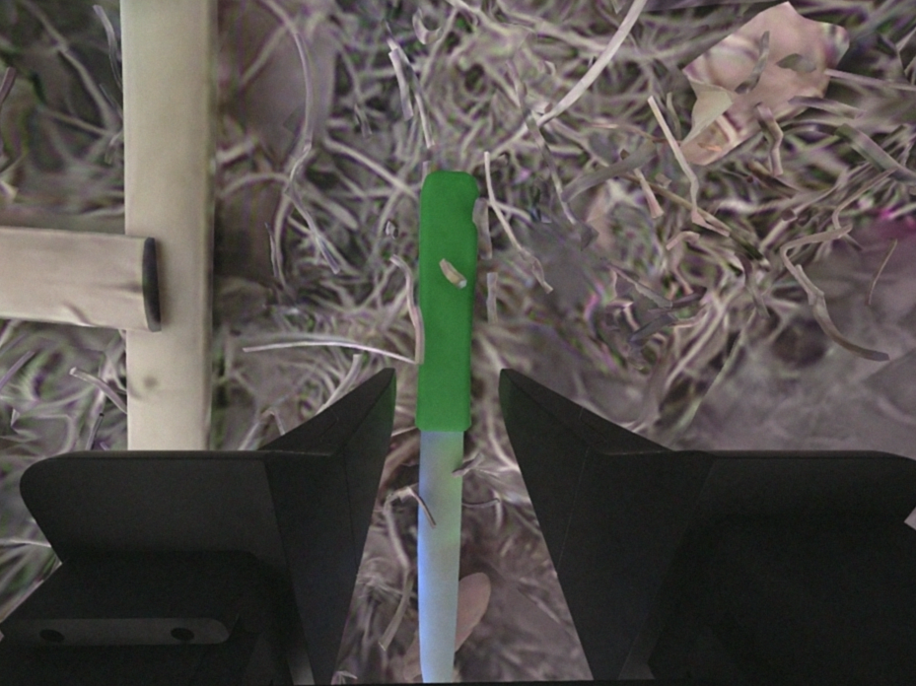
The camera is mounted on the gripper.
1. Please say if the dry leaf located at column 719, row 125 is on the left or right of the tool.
right
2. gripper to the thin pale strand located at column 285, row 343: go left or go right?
left
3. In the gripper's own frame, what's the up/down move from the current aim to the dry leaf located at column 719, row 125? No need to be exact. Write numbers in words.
four inches up
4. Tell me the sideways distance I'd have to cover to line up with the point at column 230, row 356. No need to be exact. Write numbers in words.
four inches left
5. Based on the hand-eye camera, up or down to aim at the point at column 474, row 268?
up
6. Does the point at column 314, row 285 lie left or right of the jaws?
left
